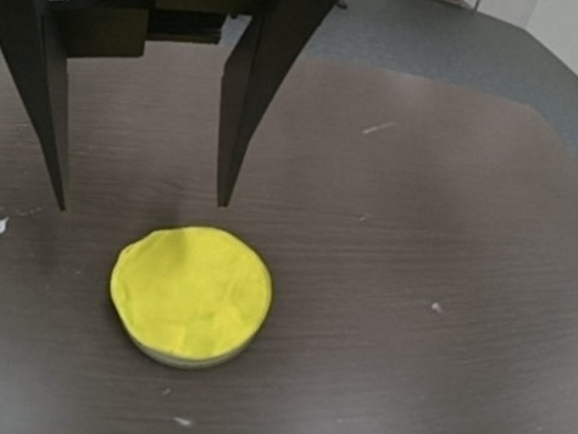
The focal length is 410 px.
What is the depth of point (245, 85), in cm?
15.7
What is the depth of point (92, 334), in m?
0.21
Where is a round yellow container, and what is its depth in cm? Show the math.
Position in the image: (160, 282)
Opposite edges: (112, 298), (270, 298)
Size in pixels = 270 - 112 = 158 px
Actual size ≈ 9.0 cm
Depth = focal length × actual size / size in pixels = 410 × 9.0 / 158 = 23.4 cm
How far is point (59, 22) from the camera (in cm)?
14.4
